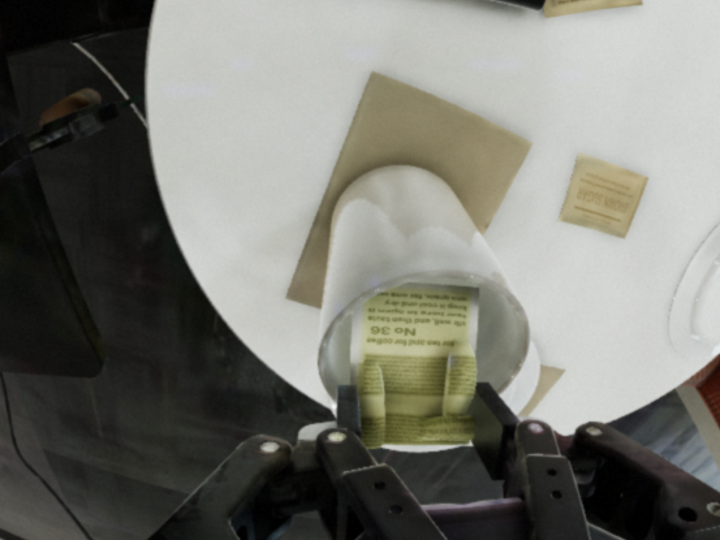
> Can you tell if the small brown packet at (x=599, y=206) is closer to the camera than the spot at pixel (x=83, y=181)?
Yep.
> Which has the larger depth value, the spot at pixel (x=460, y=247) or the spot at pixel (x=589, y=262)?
The spot at pixel (x=589, y=262).
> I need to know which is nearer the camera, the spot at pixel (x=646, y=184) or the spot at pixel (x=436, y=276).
The spot at pixel (x=436, y=276).
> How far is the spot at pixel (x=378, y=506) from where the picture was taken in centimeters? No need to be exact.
8 cm.
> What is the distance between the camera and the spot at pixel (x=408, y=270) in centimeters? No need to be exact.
15 cm.
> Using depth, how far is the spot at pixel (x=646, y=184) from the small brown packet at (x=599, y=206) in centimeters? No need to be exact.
4 cm.
